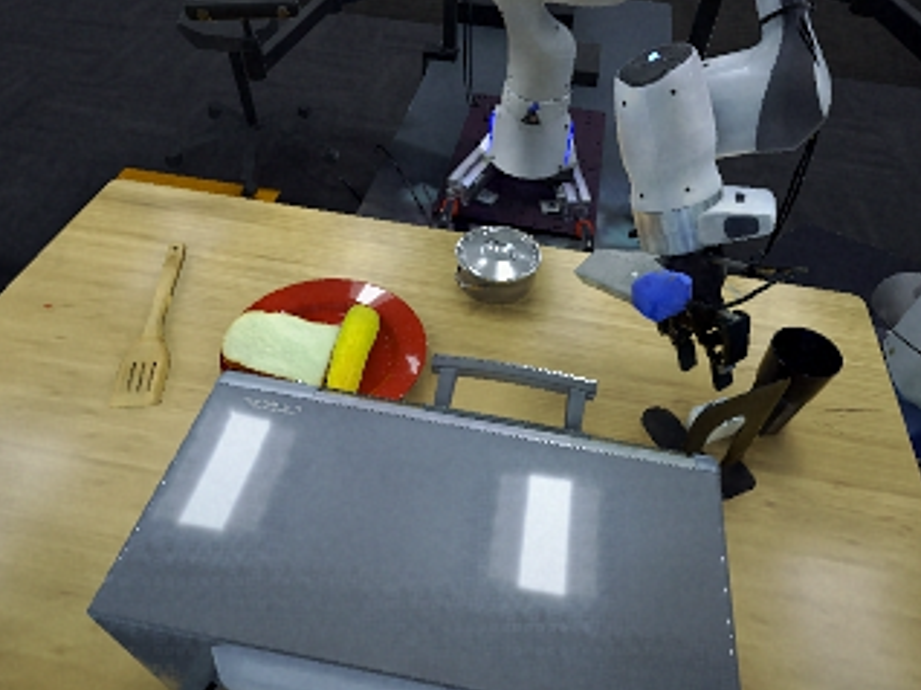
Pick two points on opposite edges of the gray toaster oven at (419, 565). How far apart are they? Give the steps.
True size ≈ 38.3 cm
Edges: (127, 540), (732, 593)
Size in the image = sqrt((732 - 127)^2 + (593 - 540)^2) = 607 px
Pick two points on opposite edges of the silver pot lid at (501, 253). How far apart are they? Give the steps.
True size ≈ 12.3 cm
Edges: (454, 253), (540, 253)
Size in the image = 540 - 454 = 86 px
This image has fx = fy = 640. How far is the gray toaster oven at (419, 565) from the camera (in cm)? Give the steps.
Depth = focal length * true size / size in the image = 640 * 38.3 / 607 = 40.4 cm
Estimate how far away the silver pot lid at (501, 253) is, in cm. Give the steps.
Depth = focal length * true size / size in the image = 640 * 12.3 / 86 = 91.5 cm
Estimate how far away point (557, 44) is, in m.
1.01
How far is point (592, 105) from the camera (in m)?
1.48
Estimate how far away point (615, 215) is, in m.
1.22
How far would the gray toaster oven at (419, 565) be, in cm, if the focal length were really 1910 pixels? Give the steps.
Depth = focal length * true size / size in the image = 1910 * 38.3 / 607 = 120.5 cm
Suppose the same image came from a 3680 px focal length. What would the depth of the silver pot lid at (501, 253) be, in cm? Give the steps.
Depth = focal length * true size / size in the image = 3680 * 12.3 / 86 = 526.3 cm
